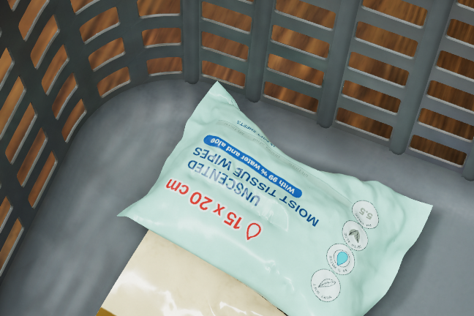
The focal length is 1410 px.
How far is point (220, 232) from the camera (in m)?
0.61
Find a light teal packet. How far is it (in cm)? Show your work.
Location: (261, 212)
Opposite edges: (172, 152), (393, 279)
Apparent size = sqrt((393 - 172)^2 + (279 - 152)^2) = 255 px
Actual size ≈ 11.4 cm
Depth = focal length * actual size / apparent size = 1410 * 11.4 / 255 = 63.0 cm
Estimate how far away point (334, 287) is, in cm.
61.0
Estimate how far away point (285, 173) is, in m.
0.63
